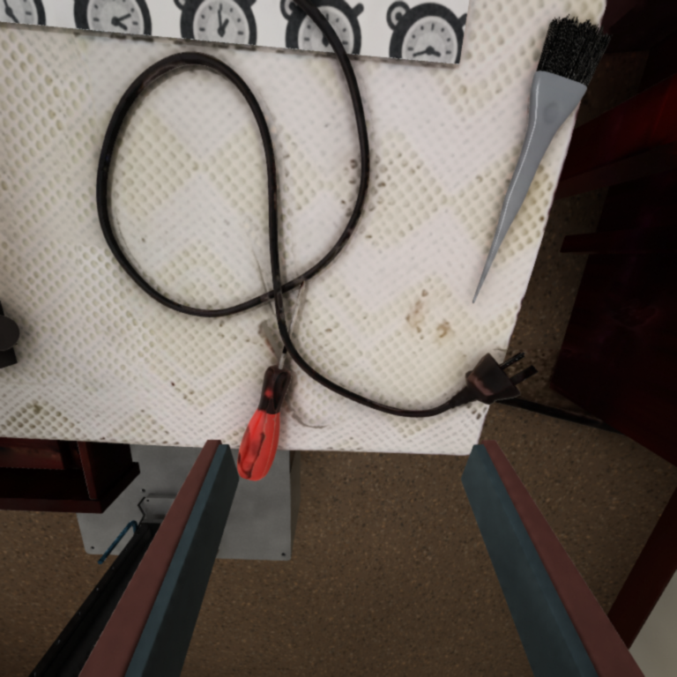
[request] Judging from the image, how far is the grey brush at <555, 81> from the red handled screwdriver at <250, 458>?
[reply] 30.9 centimetres
[request] Is the grey brush at <555, 81> more in the foreground than the long thin black strip at <581, 420>? (yes/no)
[reply] yes
[request] distance the long thin black strip at <581, 420> and the black power cord at <486, 382>
[reply] 119.3 centimetres
